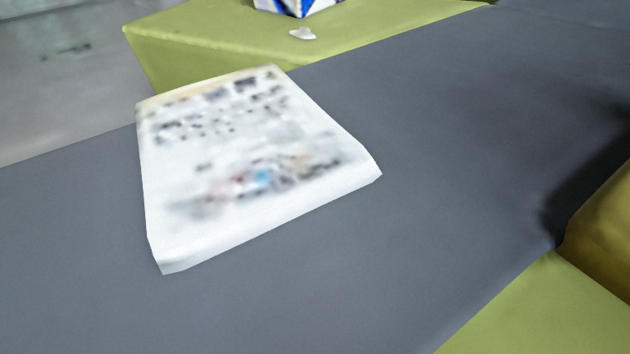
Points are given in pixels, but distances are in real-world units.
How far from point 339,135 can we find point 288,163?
0.077 metres

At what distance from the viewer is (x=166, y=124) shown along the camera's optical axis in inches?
15.98

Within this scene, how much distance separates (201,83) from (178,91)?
40 millimetres

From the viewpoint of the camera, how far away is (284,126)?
1.252ft

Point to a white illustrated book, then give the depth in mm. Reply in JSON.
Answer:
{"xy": [256, 155], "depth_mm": 344}

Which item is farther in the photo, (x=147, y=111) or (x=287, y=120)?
(x=147, y=111)

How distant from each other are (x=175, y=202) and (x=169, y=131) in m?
0.144

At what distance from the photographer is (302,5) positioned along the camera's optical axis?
695 mm

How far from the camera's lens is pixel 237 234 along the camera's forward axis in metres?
0.272

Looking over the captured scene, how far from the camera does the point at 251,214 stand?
0.282m

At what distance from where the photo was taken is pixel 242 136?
14.69 inches

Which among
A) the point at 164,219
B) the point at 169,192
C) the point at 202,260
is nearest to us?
the point at 202,260

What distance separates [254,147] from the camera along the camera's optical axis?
1.163 feet

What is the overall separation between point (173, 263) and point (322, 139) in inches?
8.30

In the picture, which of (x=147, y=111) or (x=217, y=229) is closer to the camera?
(x=217, y=229)

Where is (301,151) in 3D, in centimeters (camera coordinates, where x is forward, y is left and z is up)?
(34.2, 1.6, 3.1)

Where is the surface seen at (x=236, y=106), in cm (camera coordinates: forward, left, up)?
(42.8, 11.9, 10.8)

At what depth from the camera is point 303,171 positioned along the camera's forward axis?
31.7 cm
